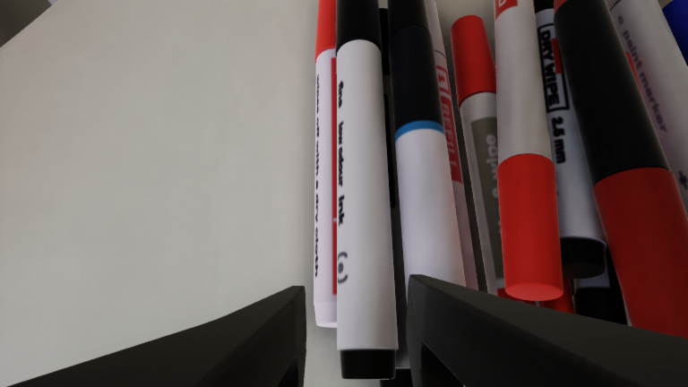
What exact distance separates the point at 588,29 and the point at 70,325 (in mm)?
188

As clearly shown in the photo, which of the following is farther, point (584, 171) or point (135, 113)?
point (135, 113)

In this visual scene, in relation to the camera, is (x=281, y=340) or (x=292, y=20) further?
(x=292, y=20)

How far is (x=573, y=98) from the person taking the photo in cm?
12.5

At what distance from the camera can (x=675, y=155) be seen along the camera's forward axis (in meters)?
0.121

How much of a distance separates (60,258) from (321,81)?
0.108 meters

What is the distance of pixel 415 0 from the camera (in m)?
0.142

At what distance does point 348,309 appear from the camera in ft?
0.330

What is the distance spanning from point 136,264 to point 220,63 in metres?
0.088

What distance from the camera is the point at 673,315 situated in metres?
0.087

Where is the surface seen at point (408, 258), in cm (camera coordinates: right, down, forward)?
(1.7, 1.7, 10.7)

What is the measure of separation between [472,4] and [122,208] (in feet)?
0.557

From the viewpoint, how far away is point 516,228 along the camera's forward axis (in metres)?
0.105

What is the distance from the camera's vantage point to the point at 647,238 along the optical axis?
0.095m

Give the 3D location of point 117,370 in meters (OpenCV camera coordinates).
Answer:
(-0.017, 0.013, 0.030)

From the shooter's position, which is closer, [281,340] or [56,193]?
[281,340]

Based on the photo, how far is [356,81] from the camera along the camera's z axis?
0.127 metres
